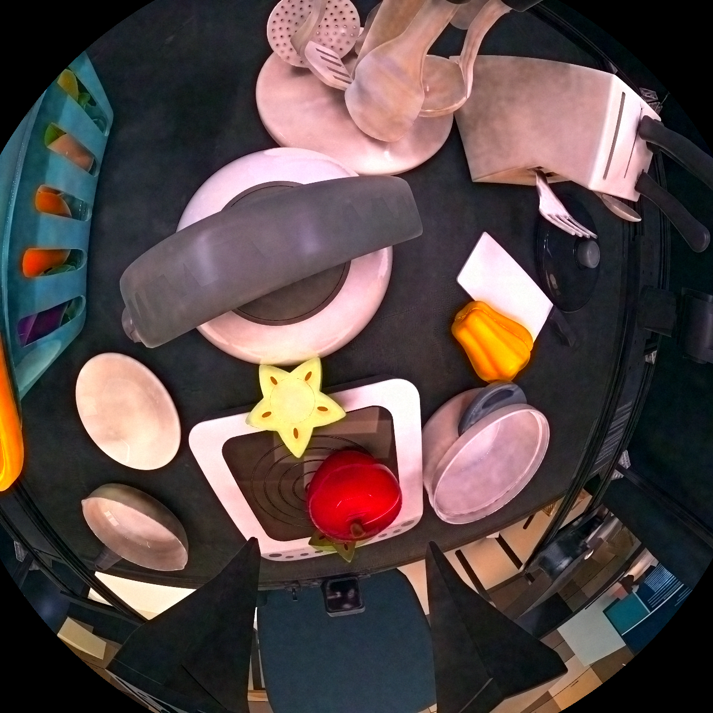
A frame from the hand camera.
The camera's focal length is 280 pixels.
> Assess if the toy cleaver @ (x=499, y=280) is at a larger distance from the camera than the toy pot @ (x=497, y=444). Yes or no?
no
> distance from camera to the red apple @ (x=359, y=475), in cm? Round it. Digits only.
14
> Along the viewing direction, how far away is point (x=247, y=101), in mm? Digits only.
122
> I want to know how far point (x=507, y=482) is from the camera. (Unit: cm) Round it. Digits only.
22
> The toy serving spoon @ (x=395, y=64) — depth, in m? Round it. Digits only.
0.07
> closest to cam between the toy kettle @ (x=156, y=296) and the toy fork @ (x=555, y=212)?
toy kettle
